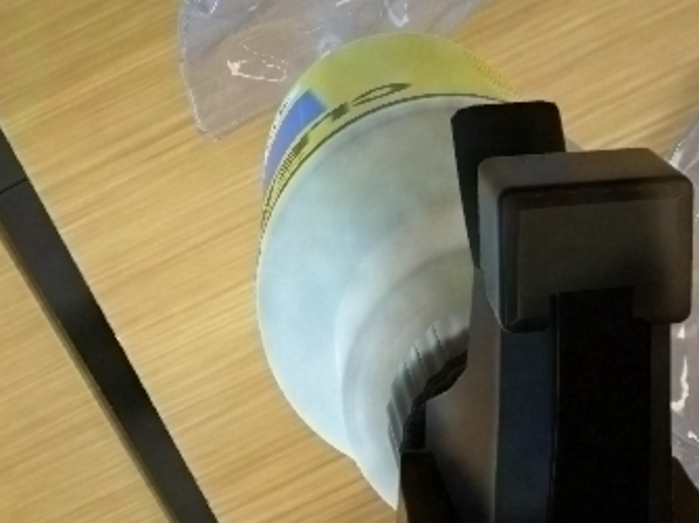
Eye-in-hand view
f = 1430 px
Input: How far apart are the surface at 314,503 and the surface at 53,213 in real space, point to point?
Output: 14.1cm.
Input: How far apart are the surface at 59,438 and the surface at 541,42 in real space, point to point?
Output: 21.7cm.
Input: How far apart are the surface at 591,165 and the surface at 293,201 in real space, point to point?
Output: 11.8cm.
